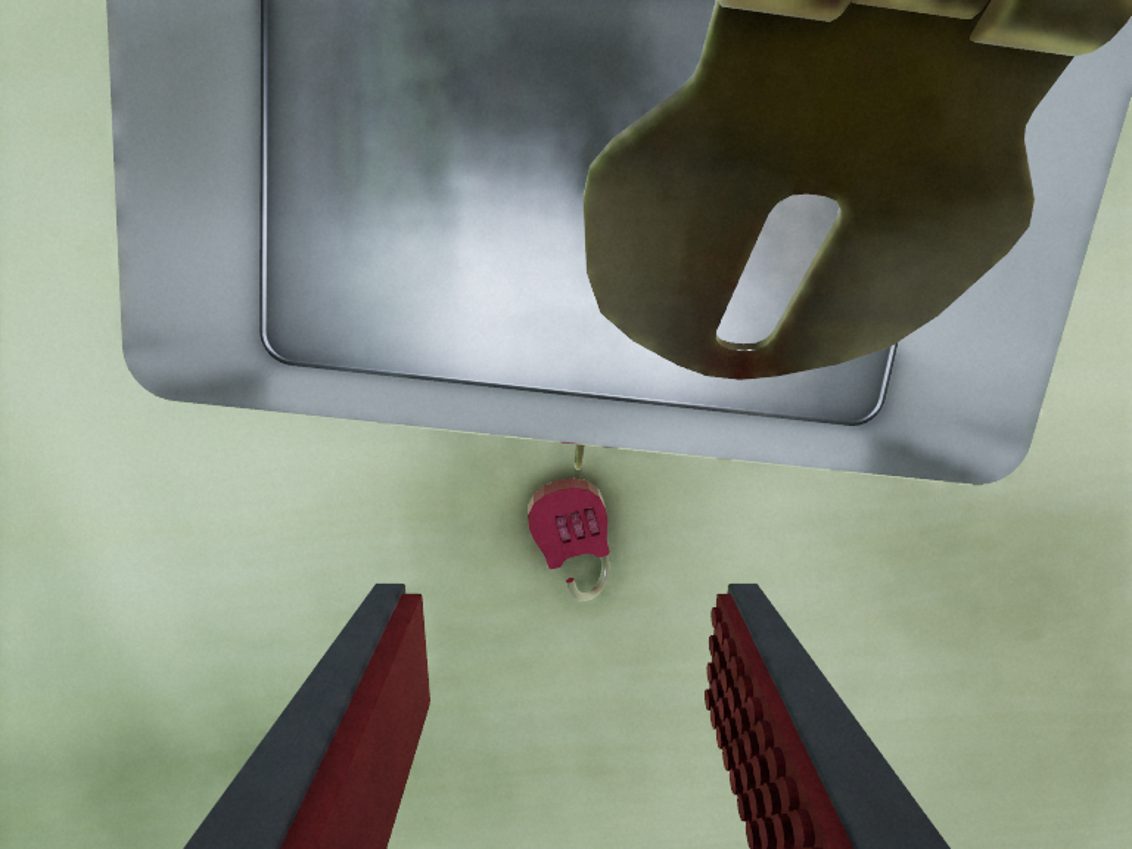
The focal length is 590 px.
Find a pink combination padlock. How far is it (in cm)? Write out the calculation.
Pixel: (557, 509)
Edges: (538, 546), (606, 534)
Size in the image = sqrt((606 - 538)**2 + (546 - 534)**2) = 69 px
Actual size ~ 2.7 cm
Distance from the camera = focal length * actual size / size in the image = 590 * 2.7 / 69 = 23.1 cm
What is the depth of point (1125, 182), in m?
0.219
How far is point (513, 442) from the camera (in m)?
0.234
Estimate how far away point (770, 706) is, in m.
0.070
